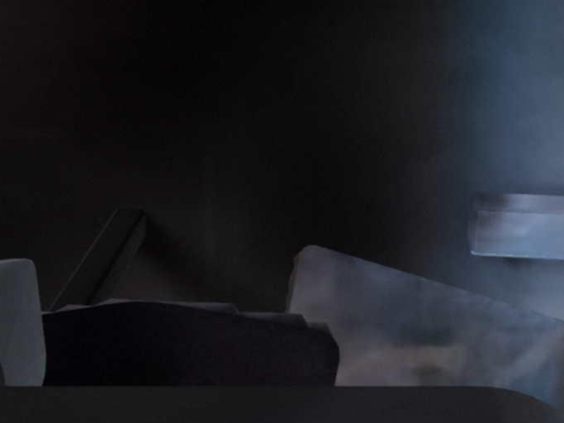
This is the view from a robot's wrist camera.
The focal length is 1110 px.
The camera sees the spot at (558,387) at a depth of 773 millimetres.
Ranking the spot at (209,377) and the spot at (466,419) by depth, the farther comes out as the spot at (209,377).
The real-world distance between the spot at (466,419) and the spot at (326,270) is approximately 732 millimetres.
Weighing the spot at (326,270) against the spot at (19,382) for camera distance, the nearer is the spot at (19,382).
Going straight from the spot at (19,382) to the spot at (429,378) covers 670 millimetres.
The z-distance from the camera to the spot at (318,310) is 783 millimetres.
